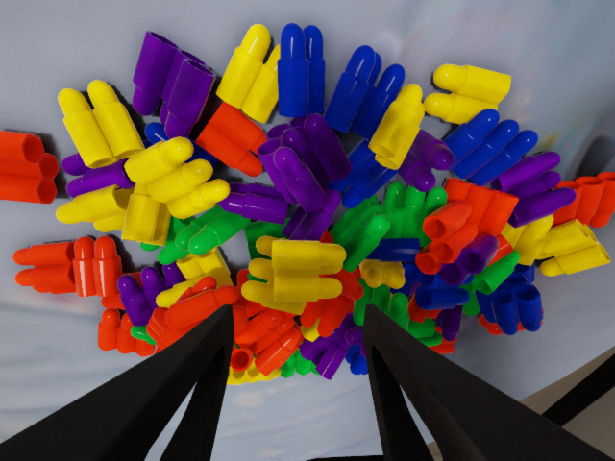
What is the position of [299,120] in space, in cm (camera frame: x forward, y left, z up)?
(16.7, 0.4, 6.1)

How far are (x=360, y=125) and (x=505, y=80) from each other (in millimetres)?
77

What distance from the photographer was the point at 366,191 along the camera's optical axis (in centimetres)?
18.2

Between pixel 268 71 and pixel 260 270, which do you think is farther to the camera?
pixel 260 270

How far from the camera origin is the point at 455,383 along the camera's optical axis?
0.201 feet

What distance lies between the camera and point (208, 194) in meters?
0.163

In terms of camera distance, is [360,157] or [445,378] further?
[360,157]

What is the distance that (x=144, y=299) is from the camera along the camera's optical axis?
0.208 meters

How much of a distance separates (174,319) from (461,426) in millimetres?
158

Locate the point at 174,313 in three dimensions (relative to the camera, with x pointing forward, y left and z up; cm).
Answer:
(17.2, 7.5, -4.7)

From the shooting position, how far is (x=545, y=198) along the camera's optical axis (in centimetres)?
18.1

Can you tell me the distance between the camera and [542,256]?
0.219 metres

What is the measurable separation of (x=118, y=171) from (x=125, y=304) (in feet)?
0.301

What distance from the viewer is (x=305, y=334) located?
22.8cm

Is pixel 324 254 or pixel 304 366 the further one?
pixel 304 366

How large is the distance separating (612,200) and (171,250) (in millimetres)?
289

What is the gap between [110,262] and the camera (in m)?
0.199
